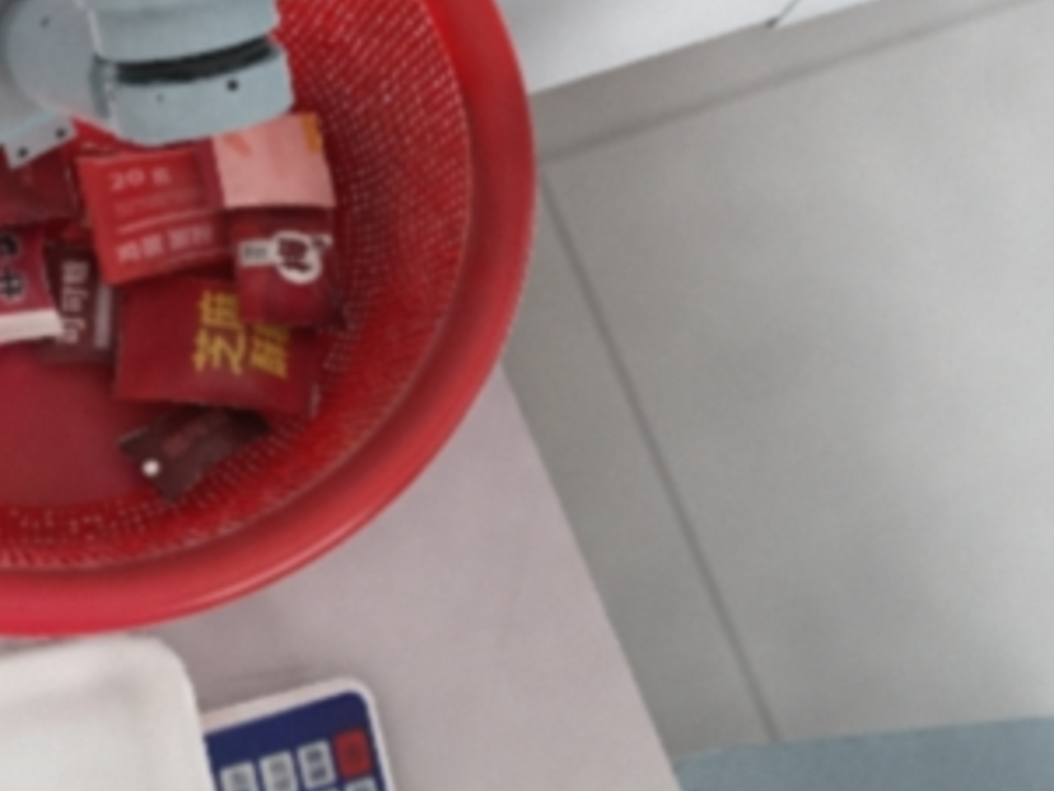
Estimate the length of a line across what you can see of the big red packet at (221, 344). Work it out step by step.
Physical size ≈ 8.0 cm
Edge pixels: (119, 333), (317, 355)
Apparent size = sqrt((317 - 119)^2 + (355 - 333)^2) = 199 px
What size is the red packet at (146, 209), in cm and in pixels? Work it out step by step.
Physical size ≈ 4.8 cm
Edge pixels: (88, 223), (205, 196)
Apparent size = sqrt((205 - 88)^2 + (223 - 196)^2) = 120 px
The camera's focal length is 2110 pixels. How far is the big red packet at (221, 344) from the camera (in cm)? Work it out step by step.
Distance from the camera = focal length * physical size / apparent size = 2110 * 8.0 / 199 = 84.8 cm
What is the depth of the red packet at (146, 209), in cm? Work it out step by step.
Distance from the camera = focal length * physical size / apparent size = 2110 * 4.8 / 120 = 84.4 cm
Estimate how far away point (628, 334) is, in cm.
174.9
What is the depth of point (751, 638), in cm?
170.3
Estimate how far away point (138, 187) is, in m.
0.87
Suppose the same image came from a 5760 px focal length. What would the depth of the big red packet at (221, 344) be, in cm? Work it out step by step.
Distance from the camera = focal length * physical size / apparent size = 5760 * 8.0 / 199 = 231.6 cm
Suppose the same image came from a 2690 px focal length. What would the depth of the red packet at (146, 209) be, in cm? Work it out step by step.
Distance from the camera = focal length * physical size / apparent size = 2690 * 4.8 / 120 = 107.6 cm
